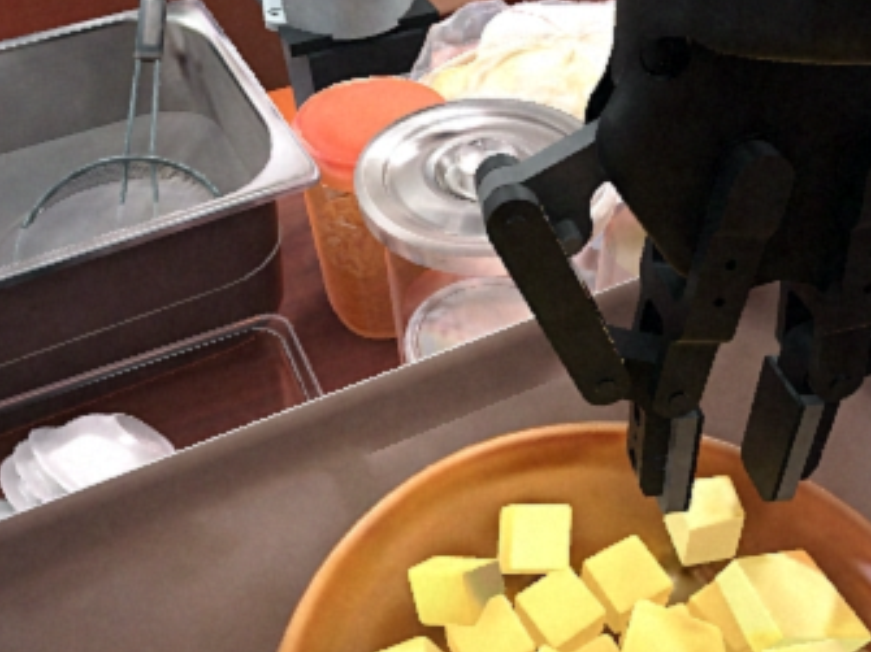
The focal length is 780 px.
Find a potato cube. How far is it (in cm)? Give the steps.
Pixel: (711, 505)
Edges: (671, 536), (740, 508)
Apparent size = √((740 − 671)² + (536 − 508)²) = 74 px
True size ≈ 2.2 cm
Distance from the camera = focal length × true size / apparent size = 780 × 2.2 / 74 = 23.2 cm
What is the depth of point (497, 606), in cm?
22.4
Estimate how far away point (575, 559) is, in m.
0.252
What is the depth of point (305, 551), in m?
0.265
